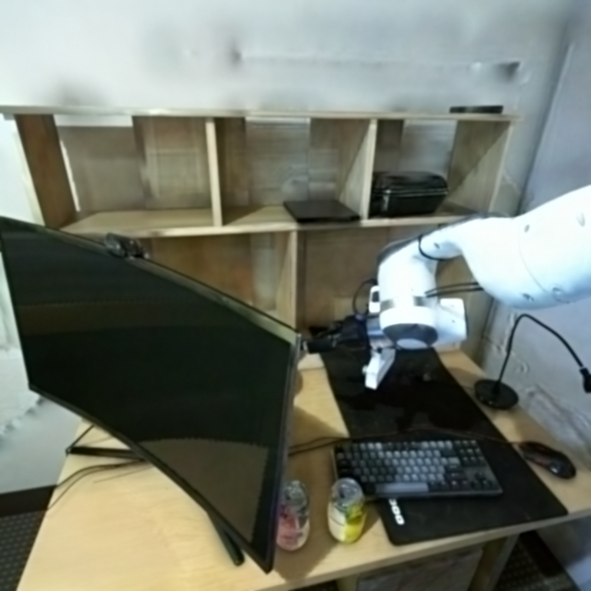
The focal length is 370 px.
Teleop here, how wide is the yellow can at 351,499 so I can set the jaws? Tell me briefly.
Roughly 7.4 centimeters.
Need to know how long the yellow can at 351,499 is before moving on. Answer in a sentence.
It measures roughly 12.1 centimeters.
